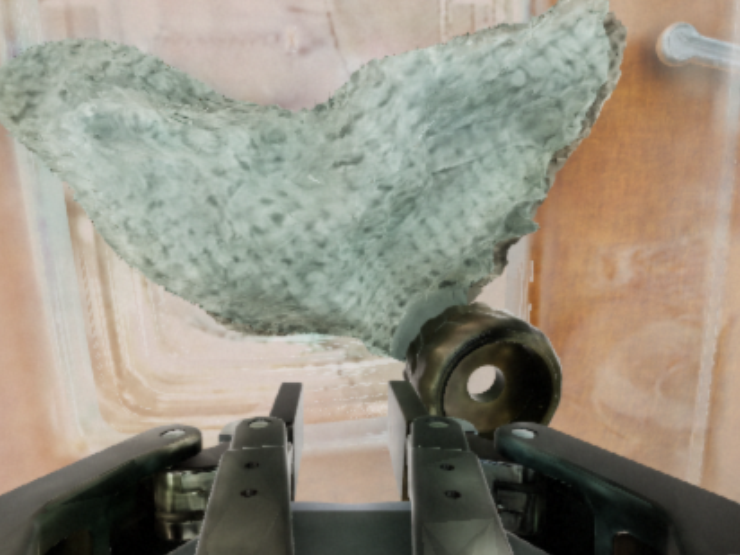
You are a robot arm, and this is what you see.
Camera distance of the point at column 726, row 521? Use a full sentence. The distance between the camera and the point at column 726, row 521 comes out to 7.1cm.
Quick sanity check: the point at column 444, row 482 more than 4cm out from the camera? Yes
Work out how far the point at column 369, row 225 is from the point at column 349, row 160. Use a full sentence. The point at column 349, row 160 lies at a distance from the point at column 369, row 225 of about 2.0cm.
